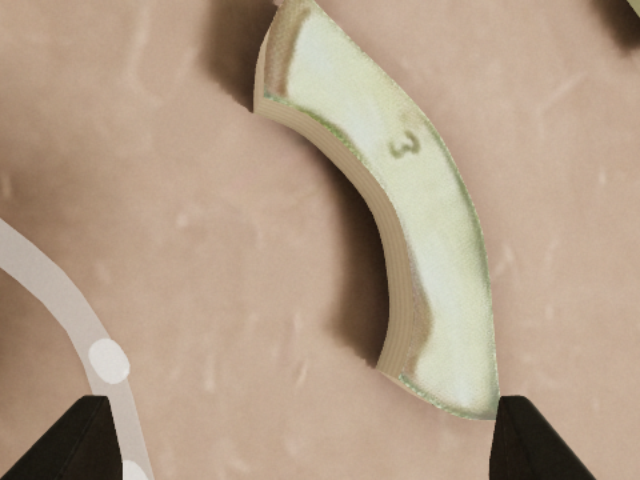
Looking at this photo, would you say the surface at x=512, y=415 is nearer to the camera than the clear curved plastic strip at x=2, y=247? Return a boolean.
True
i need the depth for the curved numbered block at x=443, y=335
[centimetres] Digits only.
18.4
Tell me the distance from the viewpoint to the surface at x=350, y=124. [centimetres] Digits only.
18.2
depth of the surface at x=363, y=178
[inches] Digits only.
7.5
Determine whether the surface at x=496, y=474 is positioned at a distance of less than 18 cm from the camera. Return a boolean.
True
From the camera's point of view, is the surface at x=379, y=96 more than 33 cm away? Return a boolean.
False
